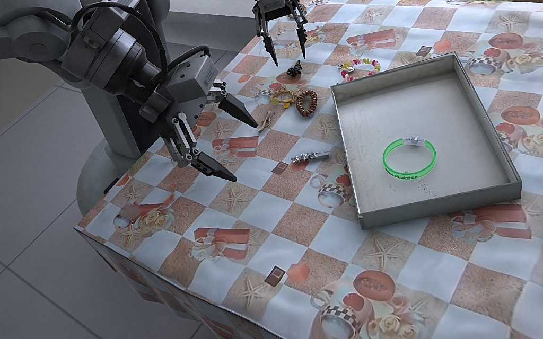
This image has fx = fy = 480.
Find the true width of the green bangle. Use m. Round it. roughly 0.08 m
how far is the green bangle near (422, 172) from the pink yellow coil bracelet near (377, 68) in real life
Use m. Round it. roughly 0.28 m
Not the length, the width: how wide is the brown coil hair tie near (312, 105) (m)? Round it. roughly 0.04 m
Say the depth of the pink yellow coil bracelet. Use m. Round it. roughly 0.90 m
